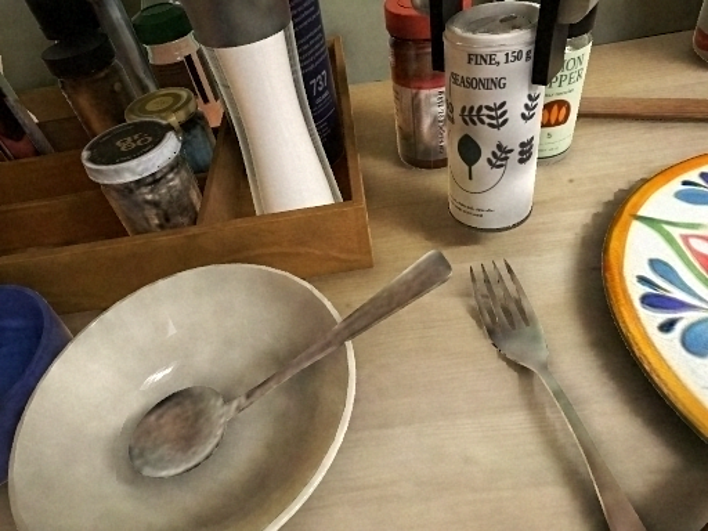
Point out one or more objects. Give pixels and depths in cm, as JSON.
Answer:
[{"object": "fork", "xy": [526, 347], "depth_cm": 24.8}, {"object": "white grinder", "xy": [266, 97], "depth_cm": 25.2}, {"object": "spoon", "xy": [154, 450], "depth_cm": 22.5}, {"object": "white shaker can", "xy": [480, 51], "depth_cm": 21.3}]

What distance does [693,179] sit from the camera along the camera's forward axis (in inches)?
11.73

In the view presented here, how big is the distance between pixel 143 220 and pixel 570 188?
0.280 m

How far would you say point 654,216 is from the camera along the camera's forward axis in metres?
0.281

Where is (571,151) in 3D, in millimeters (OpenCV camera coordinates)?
(165, -86, 363)

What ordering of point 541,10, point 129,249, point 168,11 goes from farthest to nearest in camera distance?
point 168,11 → point 129,249 → point 541,10

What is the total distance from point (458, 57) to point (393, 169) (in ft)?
0.522

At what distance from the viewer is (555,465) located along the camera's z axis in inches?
8.22

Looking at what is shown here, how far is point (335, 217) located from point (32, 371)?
0.167 m

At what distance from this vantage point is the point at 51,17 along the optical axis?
370mm

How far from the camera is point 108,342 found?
0.237 metres

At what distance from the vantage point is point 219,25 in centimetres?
22.3

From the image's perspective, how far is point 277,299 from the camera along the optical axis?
0.244 metres

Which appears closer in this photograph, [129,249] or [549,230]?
[129,249]

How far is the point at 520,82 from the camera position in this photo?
0.724 feet

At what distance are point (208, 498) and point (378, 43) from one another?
424 mm

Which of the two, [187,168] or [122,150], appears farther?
[187,168]

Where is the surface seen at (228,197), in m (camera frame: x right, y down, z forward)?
(-0.088, -0.048, 0.339)
